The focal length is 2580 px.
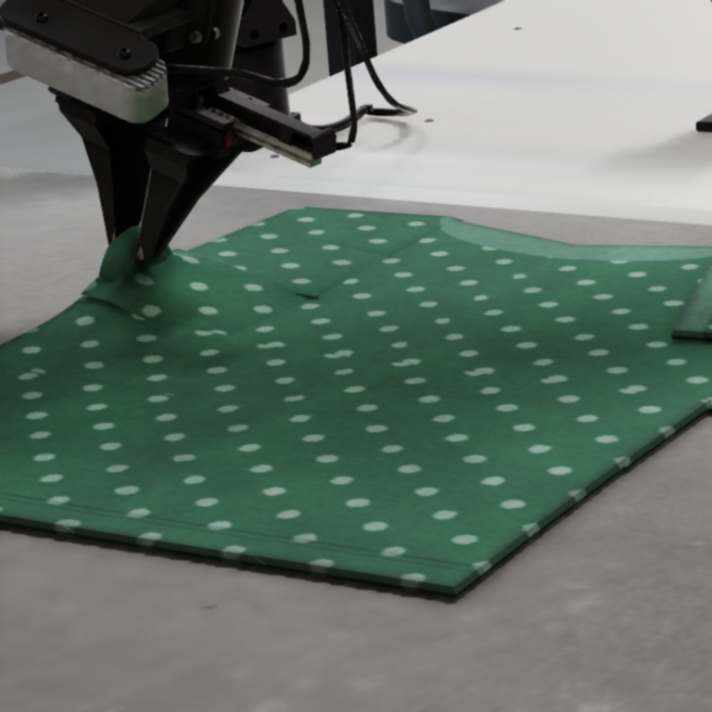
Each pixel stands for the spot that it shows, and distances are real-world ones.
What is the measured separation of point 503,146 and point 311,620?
2.093 ft

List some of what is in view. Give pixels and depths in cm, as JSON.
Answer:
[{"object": "shirt", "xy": [557, 379], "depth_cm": 105.0}]

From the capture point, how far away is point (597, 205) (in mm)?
1319

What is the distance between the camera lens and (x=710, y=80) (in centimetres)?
154.9

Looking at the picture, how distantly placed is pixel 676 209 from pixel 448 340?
23.1 centimetres

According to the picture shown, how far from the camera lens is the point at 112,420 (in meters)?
1.046

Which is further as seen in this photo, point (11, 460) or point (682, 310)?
point (682, 310)

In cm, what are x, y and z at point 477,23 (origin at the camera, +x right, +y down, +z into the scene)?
(8.3, -22.7, 176.7)

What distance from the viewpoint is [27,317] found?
1216 mm

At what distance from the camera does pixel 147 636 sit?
848mm

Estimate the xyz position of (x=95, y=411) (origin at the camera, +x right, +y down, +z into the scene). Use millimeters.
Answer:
(-107, 23, 1059)

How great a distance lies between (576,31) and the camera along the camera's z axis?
1.712m

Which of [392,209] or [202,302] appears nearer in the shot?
[202,302]

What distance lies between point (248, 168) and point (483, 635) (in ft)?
2.181

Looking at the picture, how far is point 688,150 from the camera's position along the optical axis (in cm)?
140.1

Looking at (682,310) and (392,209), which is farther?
(392,209)

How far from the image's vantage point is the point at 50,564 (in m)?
0.915

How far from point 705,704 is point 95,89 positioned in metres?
0.423
